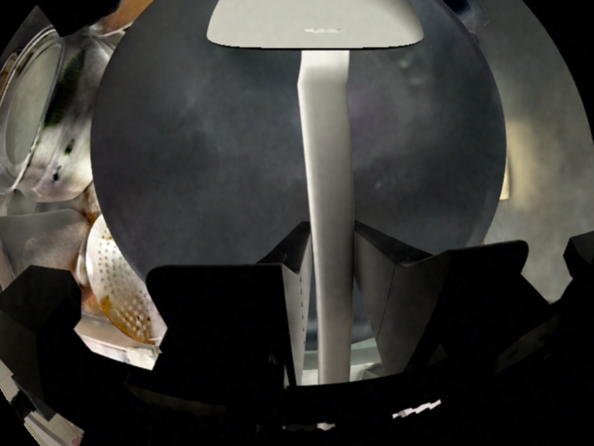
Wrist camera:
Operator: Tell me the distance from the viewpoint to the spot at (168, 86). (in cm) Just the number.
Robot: 20.6
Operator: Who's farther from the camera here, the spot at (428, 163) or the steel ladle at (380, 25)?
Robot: spot at (428, 163)
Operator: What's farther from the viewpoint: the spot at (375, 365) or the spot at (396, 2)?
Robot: spot at (375, 365)
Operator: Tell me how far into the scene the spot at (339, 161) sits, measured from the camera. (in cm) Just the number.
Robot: 8.6
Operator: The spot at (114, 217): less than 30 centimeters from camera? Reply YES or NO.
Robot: YES
